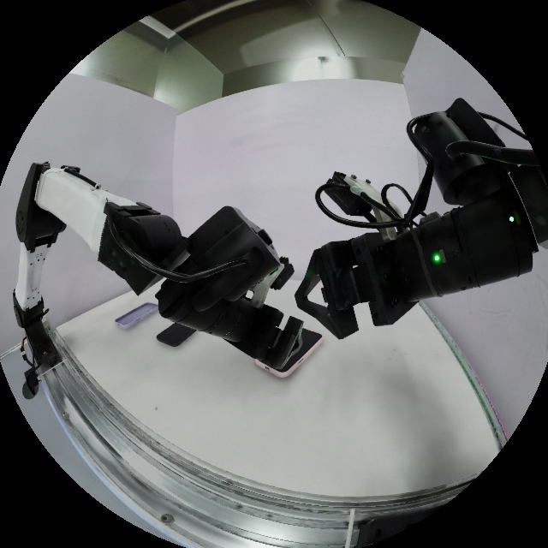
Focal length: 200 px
### The purple phone case at column 137, row 312 vs the spot at column 246, row 366: is the first one farther from the camera?
yep

### how much behind the spot at column 341, row 413 is the pink phone case at column 311, row 349
approximately 13.5 centimeters

### The purple phone case at column 137, row 312 is how far from the pink phone case at column 311, row 349?
approximately 52.4 centimeters

### Could you estimate how far the spot at column 353, row 443 is from the camera?
approximately 17.5 centimeters

### What is the distance between the camera and the spot at column 117, row 335?
approximately 39.5 centimeters

### Which of these is closer to the viewer: the spot at column 207, row 329 or the spot at column 318, row 189?
the spot at column 318, row 189

### How much is the distance from the spot at column 207, row 329 to the spot at column 353, row 443?
approximately 23.6 centimeters

### how far apart the spot at column 117, row 335 and the spot at column 318, row 189
approximately 56.4 centimeters

